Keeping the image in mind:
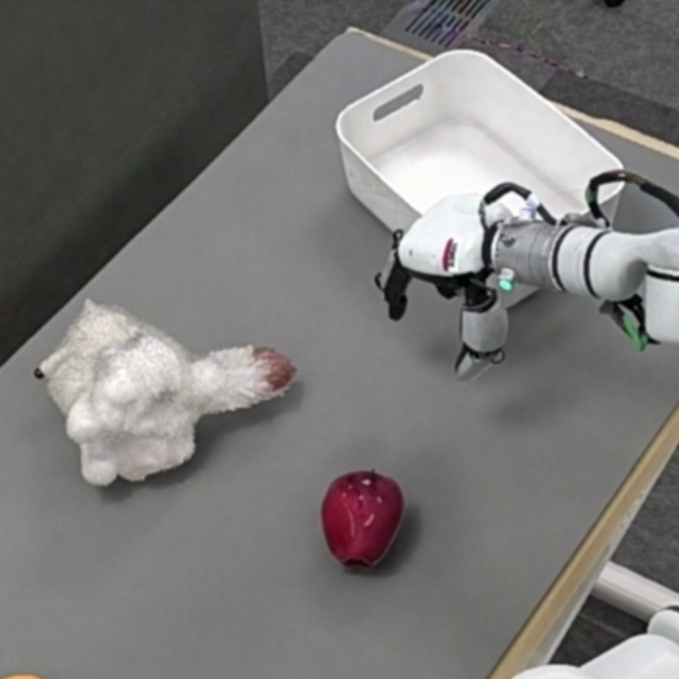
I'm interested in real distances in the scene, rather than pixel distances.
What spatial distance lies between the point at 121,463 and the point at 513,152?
0.592 metres

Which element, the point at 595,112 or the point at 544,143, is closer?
the point at 544,143

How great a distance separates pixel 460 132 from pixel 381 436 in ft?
1.428

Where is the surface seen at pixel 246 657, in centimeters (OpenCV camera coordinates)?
(-8.1, 27.7, 142.1)

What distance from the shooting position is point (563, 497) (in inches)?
59.49

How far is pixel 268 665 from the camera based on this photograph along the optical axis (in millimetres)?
1415

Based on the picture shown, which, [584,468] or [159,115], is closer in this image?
[584,468]

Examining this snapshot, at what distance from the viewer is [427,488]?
152.6 cm

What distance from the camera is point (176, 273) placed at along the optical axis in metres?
1.719

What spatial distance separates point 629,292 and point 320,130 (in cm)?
61.9

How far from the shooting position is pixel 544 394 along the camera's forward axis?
5.218 feet

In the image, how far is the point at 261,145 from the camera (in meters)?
1.841

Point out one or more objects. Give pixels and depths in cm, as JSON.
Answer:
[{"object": "red apple", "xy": [358, 521], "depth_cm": 142.7}, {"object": "white plush toy", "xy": [112, 400], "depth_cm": 145.1}]

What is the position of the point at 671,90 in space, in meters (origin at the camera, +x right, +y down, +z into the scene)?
(0.626, -0.470, 3.029)

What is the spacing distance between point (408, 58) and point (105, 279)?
47.5cm

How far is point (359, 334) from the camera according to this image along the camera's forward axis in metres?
1.652

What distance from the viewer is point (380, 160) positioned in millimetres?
1811

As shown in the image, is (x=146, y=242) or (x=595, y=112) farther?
(x=595, y=112)
